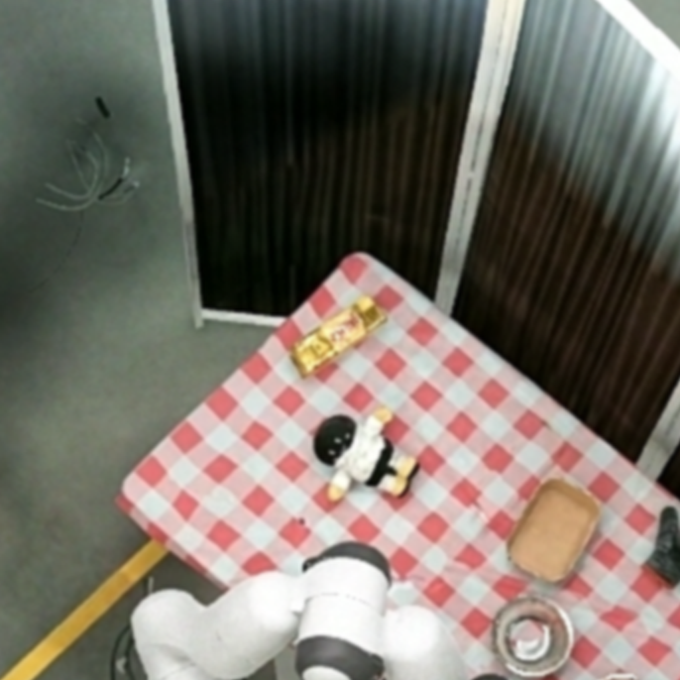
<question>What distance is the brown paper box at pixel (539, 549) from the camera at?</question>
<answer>3.62 metres</answer>
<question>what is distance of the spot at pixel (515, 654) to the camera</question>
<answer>3.57 metres</answer>
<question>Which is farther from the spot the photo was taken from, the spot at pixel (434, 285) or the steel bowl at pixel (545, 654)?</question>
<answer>the spot at pixel (434, 285)</answer>
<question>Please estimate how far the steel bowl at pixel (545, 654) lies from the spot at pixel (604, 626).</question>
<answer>0.11 metres</answer>
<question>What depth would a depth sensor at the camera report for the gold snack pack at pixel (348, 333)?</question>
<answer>3.69 metres</answer>
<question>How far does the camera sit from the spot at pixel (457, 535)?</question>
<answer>3.63 metres</answer>
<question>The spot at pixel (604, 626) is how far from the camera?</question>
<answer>3.59 metres</answer>
